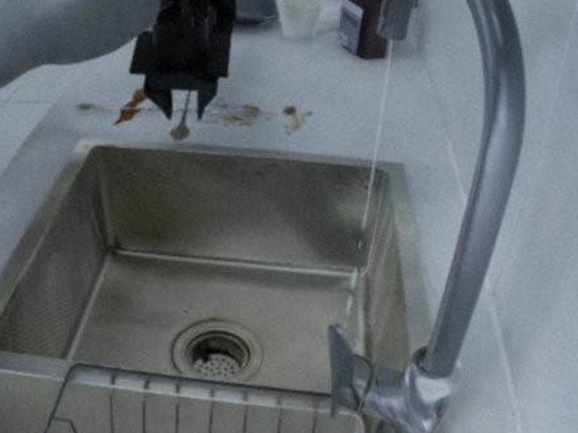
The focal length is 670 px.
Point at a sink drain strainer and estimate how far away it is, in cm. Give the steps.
Location: (237, 357)
Endpoints: (187, 356), (247, 356)
Apparent size = 247 - 187 = 60 px
Actual size ≈ 7.3 cm
Distance from the camera = focal length · actual size / apparent size = 670 · 7.3 / 60 = 81.5 cm
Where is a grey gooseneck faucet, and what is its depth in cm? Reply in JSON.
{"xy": [424, 405], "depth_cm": 44.6}
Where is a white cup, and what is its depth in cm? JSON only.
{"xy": [296, 17], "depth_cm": 113.3}
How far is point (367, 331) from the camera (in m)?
0.835
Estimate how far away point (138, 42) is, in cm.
69.2
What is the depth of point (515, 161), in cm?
32.7
